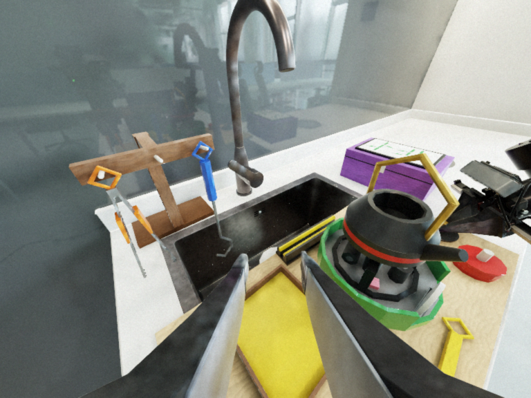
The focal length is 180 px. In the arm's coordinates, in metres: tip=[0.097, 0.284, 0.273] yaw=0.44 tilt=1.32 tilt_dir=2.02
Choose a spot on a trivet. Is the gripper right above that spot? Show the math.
Trivet: pixel (368, 276)
Spot straight below the gripper: (273, 363)
Error right in the image ≈ 0.116 m
Error up in the image ≈ 0.063 m
Image right, in the arm's axes = (cos(yaw), sin(yaw)) = (cos(0.44), sin(0.44)) = (0.905, 0.426)
Image up, in the arm's axes = (-sin(yaw), cos(yaw)) = (-0.426, 0.905)
Move = error right × image right + error up × image up = 0.116 × (0.905, 0.426) + 0.063 × (-0.426, 0.905) = (0.078, 0.106) m
New position = tip + move = (0.097, 0.284) + (0.078, 0.106) = (0.175, 0.390) m
Distance to move = √(0.078² + 0.106²) = 0.132 m
Lined up (within 0.02 m)? 0.132 ≥ 0.02, so no
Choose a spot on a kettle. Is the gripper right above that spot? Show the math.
Kettle: pixel (401, 235)
Spot straight below the gripper: (273, 363)
Error right in the image ≈ 0.133 m
Error up in the image ≈ 0.070 m
Image right, in the arm's axes = (cos(yaw), sin(yaw)) = (cos(0.44), sin(0.44)) = (0.905, 0.426)
Image up, in the arm's axes = (-sin(yaw), cos(yaw)) = (-0.426, 0.905)
Move = error right × image right + error up × image up = 0.133 × (0.905, 0.426) + 0.070 × (-0.426, 0.905) = (0.091, 0.120) m
New position = tip + move = (0.097, 0.284) + (0.091, 0.120) = (0.188, 0.404) m
Distance to move = √(0.091² + 0.120²) = 0.151 m
Lined up (within 0.02 m)? 0.151 ≥ 0.02, so no
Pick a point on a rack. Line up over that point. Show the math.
Rack: pixel (202, 210)
Spot straight below the gripper: (273, 363)
Error right in the image ≈ -0.170 m
Error up in the image ≈ 0.294 m
Image right, in the arm's axes = (cos(yaw), sin(yaw)) = (cos(0.44), sin(0.44)) = (0.905, 0.426)
Image up, in the arm's axes = (-sin(yaw), cos(yaw)) = (-0.426, 0.905)
Move = error right × image right + error up × image up = -0.170 × (0.905, 0.426) + 0.294 × (-0.426, 0.905) = (-0.279, 0.194) m
New position = tip + move = (0.097, 0.284) + (-0.279, 0.194) = (-0.182, 0.478) m
Distance to move = √((-0.279)² + 0.194²) = 0.340 m
Already lined up (within 0.02 m)? 0.340 ≥ 0.02, so no
